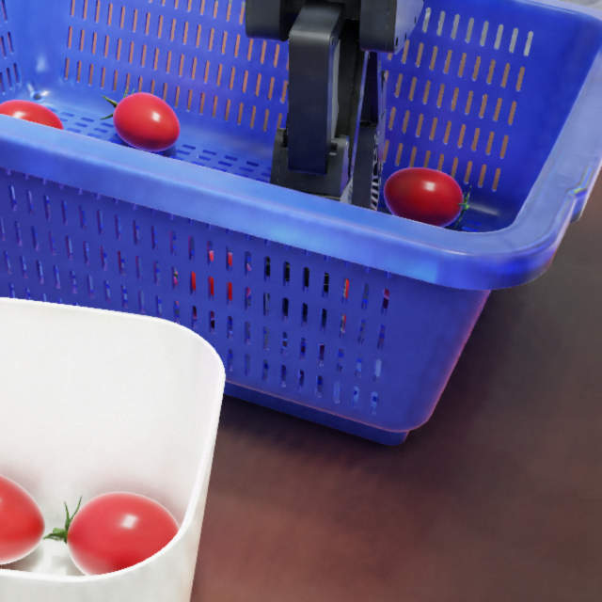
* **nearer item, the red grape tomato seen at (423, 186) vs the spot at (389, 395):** The spot at (389, 395).
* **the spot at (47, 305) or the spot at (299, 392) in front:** The spot at (47, 305).
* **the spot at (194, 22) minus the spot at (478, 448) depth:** 16cm.
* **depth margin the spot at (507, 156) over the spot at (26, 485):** 21cm.
